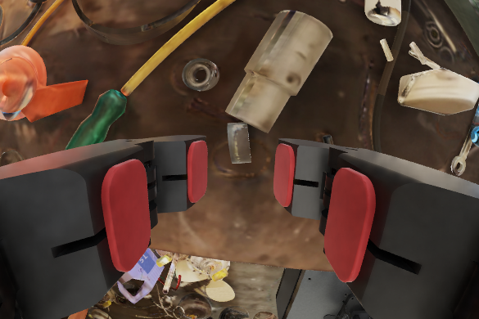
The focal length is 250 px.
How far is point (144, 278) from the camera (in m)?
0.965
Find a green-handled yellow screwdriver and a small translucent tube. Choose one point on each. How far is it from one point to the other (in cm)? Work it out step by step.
Green-handled yellow screwdriver: pixel (116, 101), depth ≈ 15.5 cm
Small translucent tube: pixel (241, 146), depth ≈ 15.8 cm
Difference in the image plane ≈ 9.7 cm
Depth difference = 15.8 − 15.5 = 0.3 cm
Straight-line distance = √(difference in the image plane² + depth difference²) = √(9.7² + 0.3²) = 9.7 cm
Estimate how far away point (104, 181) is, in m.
0.060
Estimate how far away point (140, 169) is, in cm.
7.9
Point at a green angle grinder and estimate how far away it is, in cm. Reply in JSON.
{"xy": [478, 51], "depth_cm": 12.2}
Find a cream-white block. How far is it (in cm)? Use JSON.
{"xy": [425, 88], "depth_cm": 13.0}
